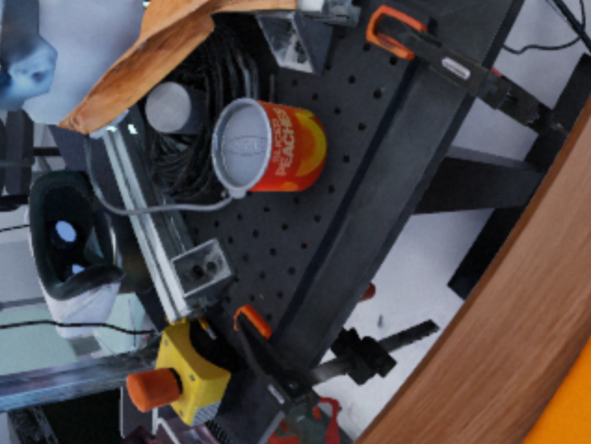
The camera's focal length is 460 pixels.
The yellow emergency stop box near <197, 376> and the black orange clamp near <294, 383>: distance?
[a] 0.058 m
[b] 0.101 m
Answer: b
Pixel <513, 127> and pixel <210, 229>: distance?
[a] 0.165 m
[b] 0.463 m
[c] 0.276 m
[d] 0.777 m
Answer: d
Pixel <428, 301> and pixel <326, 235>: distance?
[a] 1.460 m
[b] 0.841 m
Answer: b
